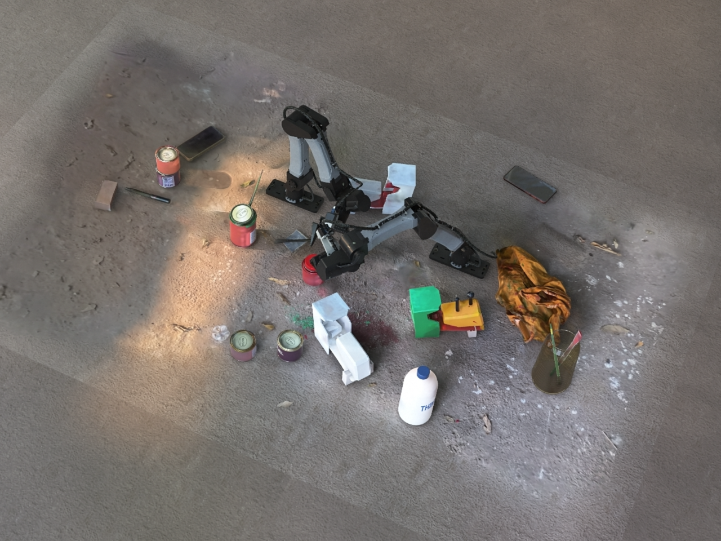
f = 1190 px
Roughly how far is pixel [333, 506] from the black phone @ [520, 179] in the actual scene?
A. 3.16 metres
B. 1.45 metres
B
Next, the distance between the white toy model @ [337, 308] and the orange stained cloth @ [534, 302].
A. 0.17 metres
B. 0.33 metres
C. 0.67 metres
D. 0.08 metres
C
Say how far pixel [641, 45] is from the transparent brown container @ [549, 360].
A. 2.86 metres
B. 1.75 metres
B
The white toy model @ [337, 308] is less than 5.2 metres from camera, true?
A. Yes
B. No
A
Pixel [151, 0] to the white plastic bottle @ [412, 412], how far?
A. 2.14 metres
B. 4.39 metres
A
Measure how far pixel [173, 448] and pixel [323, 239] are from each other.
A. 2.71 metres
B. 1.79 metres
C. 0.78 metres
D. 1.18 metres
C
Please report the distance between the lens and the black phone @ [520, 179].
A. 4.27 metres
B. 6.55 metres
A
